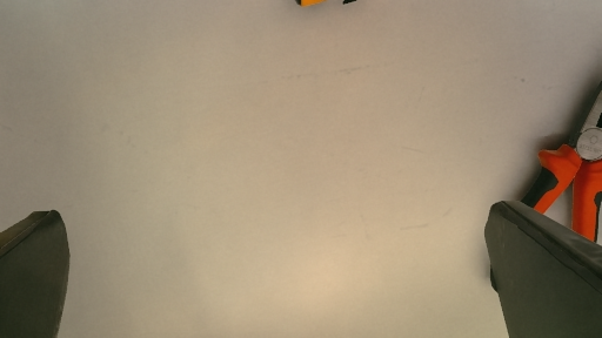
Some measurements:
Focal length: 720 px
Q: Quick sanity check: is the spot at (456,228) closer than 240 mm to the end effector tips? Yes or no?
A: no
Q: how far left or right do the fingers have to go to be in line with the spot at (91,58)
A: left: 105 mm
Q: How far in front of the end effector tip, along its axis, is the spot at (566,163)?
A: about 165 mm
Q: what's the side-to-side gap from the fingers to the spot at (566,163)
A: right: 164 mm
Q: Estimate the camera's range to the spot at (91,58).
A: about 398 mm
